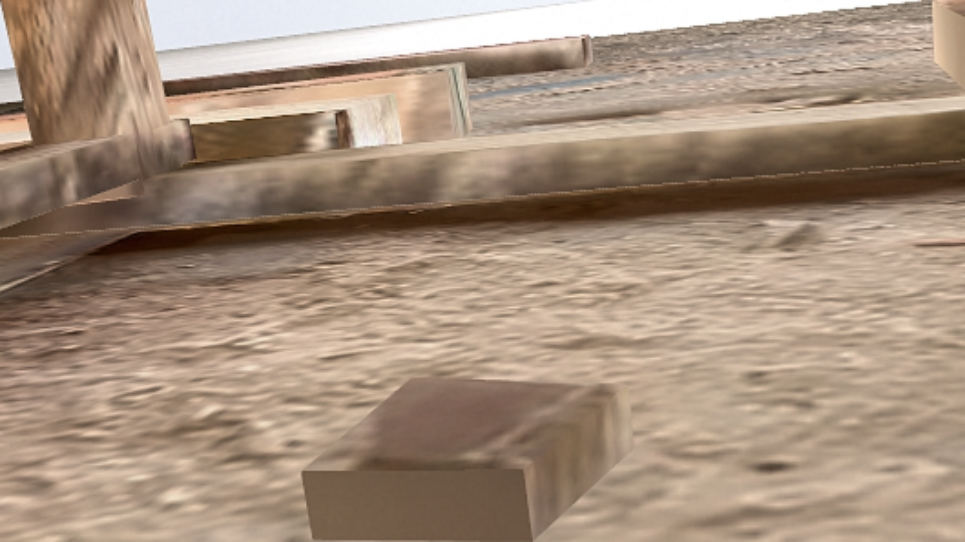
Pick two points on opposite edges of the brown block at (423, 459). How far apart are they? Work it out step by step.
True size ≈ 5.7 cm
Opposite edges: (313, 459), (619, 459)
Size in the image = 619 − 313 = 306 px
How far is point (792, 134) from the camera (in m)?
0.54
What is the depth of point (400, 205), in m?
0.59
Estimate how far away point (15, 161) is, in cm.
53.9
